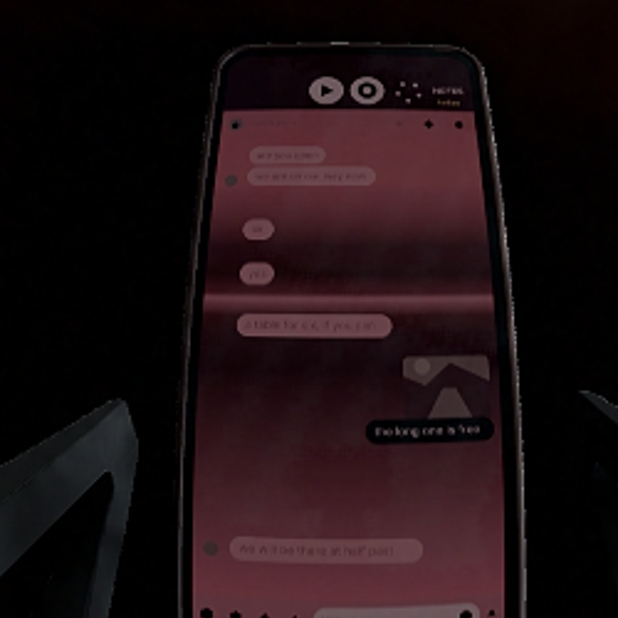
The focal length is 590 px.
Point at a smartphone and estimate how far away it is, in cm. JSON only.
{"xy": [322, 577], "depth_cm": 10.8}
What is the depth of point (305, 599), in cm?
10.6
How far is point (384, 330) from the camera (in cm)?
12.9
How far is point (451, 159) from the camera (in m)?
0.146
